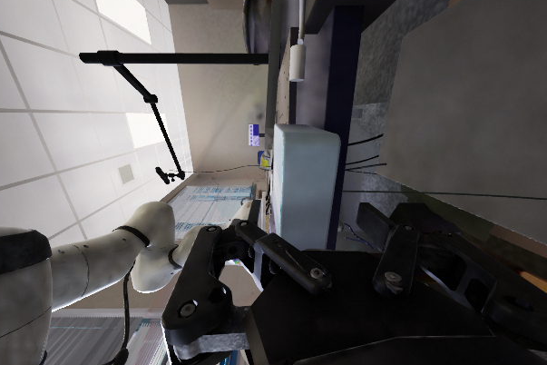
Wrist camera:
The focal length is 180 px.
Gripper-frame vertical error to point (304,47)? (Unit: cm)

up 14.2

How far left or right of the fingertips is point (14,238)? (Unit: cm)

left 32.6

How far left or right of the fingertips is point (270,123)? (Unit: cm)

left 3.0

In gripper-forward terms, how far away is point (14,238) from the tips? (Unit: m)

0.010

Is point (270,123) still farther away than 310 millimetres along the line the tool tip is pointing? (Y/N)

Y

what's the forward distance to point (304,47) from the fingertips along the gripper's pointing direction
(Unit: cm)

5.6

